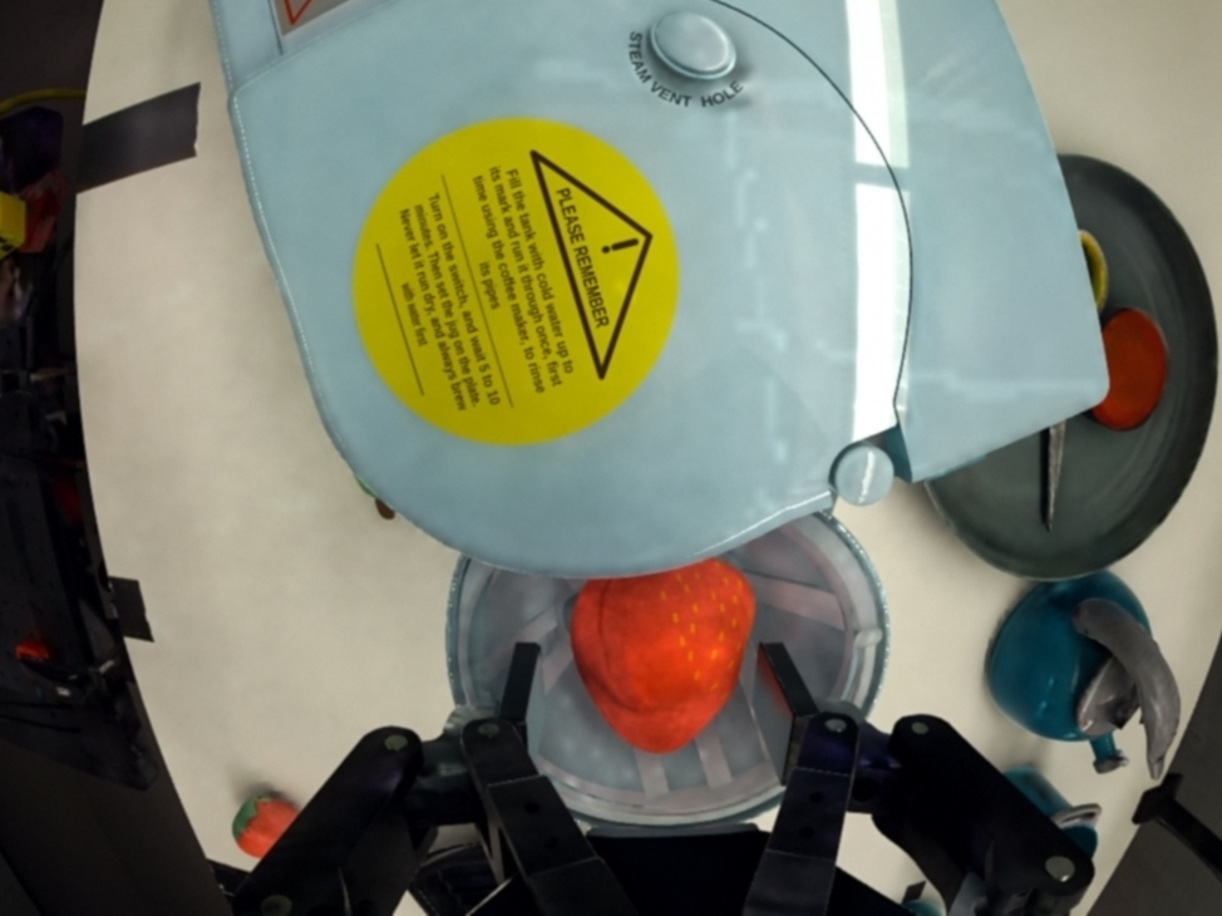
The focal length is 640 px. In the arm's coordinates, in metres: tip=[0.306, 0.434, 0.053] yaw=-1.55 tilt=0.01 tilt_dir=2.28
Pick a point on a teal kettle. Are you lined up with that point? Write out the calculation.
Teal kettle: at (1044, 659)
Spot straight below the gripper: (646, 624)
Offset right in the image ≈ 0.256 m
Offset up in the image ≈ -0.099 m
Image right, in the arm's axes = (cos(yaw), sin(yaw)) = (cos(-1.55), sin(-1.55)) = (0.021, -1.000)
Image up, in the arm's axes = (-sin(yaw), cos(yaw)) = (1.000, 0.021)
Move = offset right × image right + offset up × image up = 0.256 × (0.021, -1.000) + (-0.099) × (1.000, 0.021) = (-0.094, -0.258) m
Goal = tip + move = (0.306, 0.434) + (-0.094, -0.258) = (0.212, 0.176) m
Length of the move = √((-0.094)² + (-0.258)²) = 0.275 m
Lined up (within 0.02 m)? 0.275 ≥ 0.02, so no
